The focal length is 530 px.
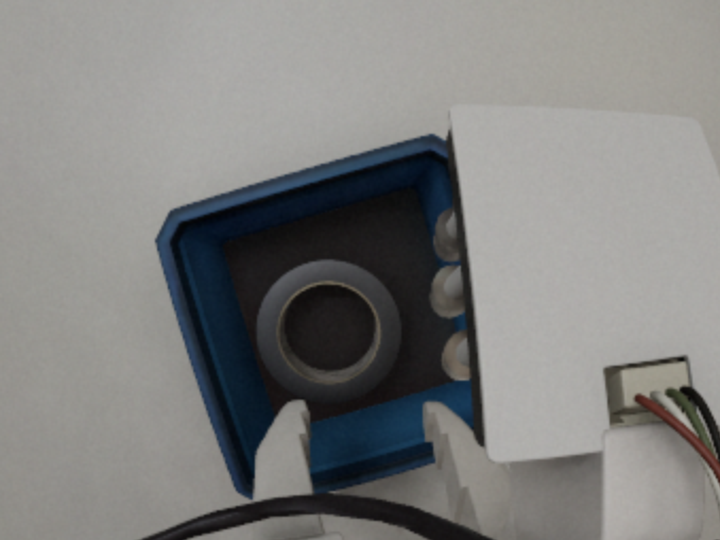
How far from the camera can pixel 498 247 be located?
4.7 centimetres

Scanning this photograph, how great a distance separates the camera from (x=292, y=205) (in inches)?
7.83

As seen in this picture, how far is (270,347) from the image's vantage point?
0.21 m

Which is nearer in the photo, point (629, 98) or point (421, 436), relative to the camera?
point (421, 436)

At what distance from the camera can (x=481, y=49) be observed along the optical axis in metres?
0.23

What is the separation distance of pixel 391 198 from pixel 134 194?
0.12 meters

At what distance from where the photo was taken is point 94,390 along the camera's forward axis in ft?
0.76

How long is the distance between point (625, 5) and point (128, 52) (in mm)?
257

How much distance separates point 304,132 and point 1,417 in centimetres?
21.8

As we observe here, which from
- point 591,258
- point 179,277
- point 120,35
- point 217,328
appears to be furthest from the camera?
point 120,35

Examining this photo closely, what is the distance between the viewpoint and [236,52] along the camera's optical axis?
0.23m

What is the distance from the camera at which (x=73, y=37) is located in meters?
0.23

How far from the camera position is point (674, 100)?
0.24m

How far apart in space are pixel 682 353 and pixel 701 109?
0.865 ft

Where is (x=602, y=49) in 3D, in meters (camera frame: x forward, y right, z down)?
(0.234, 0.123, -0.109)

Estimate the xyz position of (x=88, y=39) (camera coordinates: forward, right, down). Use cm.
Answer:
(22.6, -13.7, -11.5)

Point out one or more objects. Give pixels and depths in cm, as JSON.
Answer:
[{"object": "black tape roll", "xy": [353, 279], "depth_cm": 21.2}]

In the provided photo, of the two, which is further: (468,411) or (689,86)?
(689,86)
